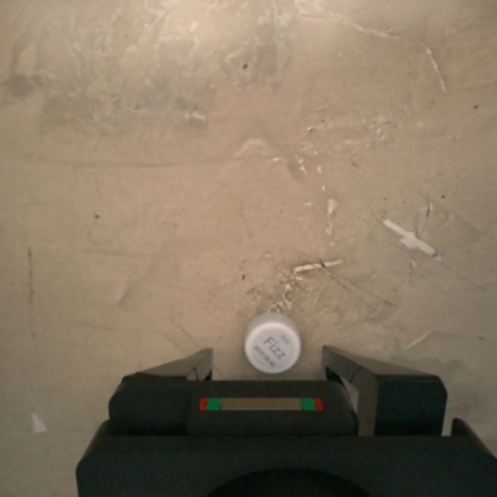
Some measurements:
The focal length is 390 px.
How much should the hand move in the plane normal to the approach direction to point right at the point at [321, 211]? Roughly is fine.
Right 0.03 m, up 0.08 m
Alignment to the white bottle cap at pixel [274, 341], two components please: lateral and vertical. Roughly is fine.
Right 0.00 m, up 0.01 m
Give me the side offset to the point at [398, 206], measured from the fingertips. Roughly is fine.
Right 0.07 m
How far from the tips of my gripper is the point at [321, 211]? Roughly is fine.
0.08 m
